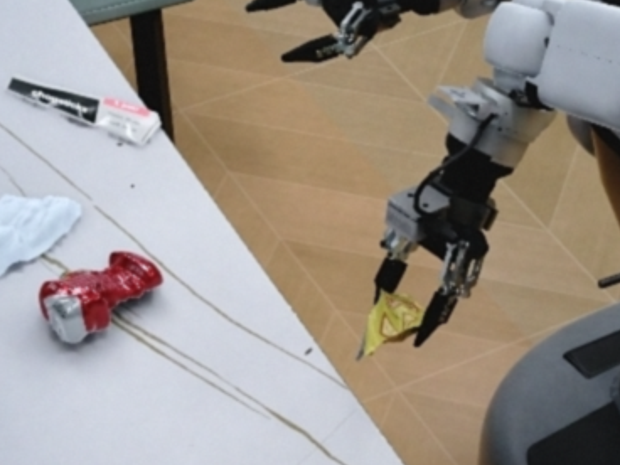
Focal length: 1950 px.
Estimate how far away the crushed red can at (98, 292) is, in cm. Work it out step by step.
True size ≈ 11.9 cm
Endpoints: (45, 318), (156, 266)
Size in the image = √((156 − 45)² + (318 − 266)²) = 123 px
Distance = focal length × true size ÷ size in the image = 1950 × 11.9 ÷ 123 = 188.7 cm
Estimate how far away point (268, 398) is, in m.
1.834
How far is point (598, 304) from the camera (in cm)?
304.6
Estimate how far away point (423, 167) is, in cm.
330.7
